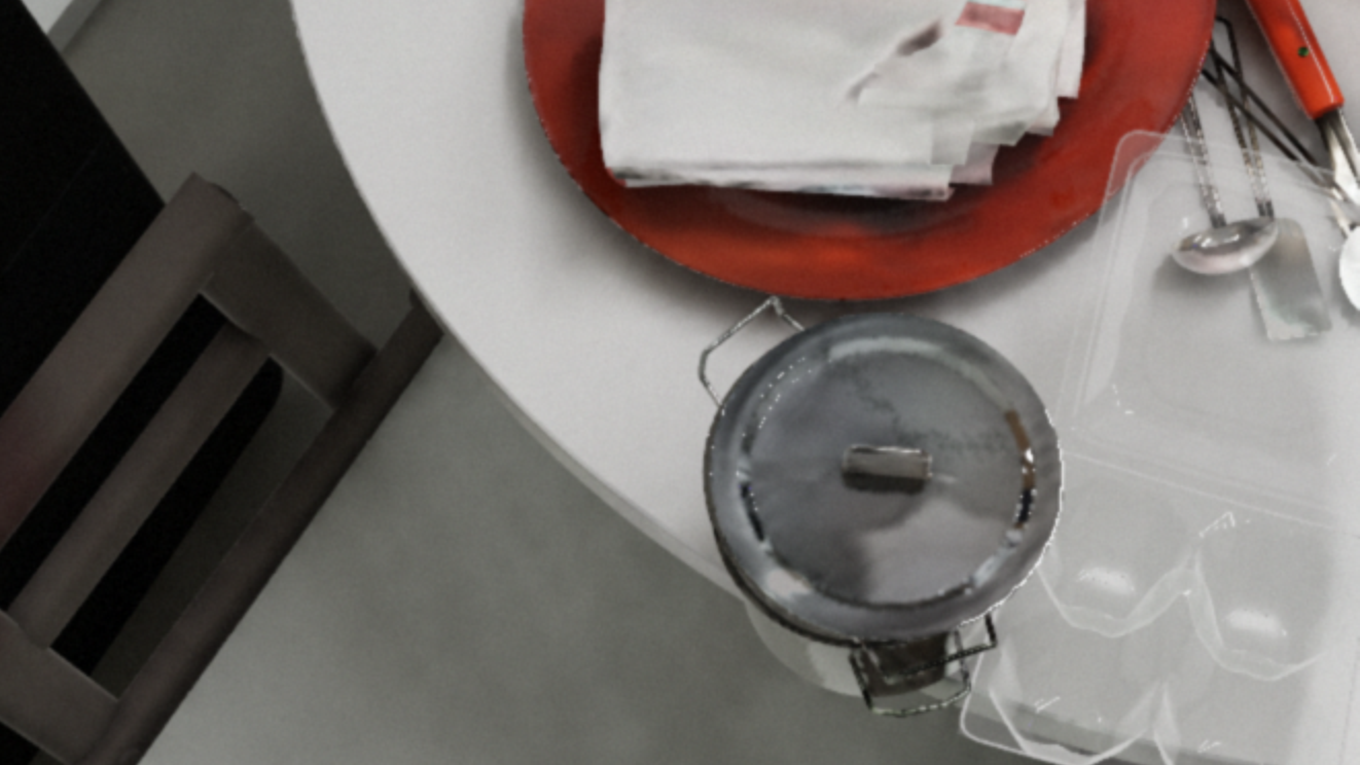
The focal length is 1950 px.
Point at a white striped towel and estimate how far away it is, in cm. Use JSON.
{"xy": [871, 91], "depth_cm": 66.2}
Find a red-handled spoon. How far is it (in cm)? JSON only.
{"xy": [1303, 70], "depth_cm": 69.4}
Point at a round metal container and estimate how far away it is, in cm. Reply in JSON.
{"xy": [710, 511], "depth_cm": 58.0}
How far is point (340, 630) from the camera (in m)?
1.068
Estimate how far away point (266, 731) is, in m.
1.061
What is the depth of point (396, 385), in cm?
108.7
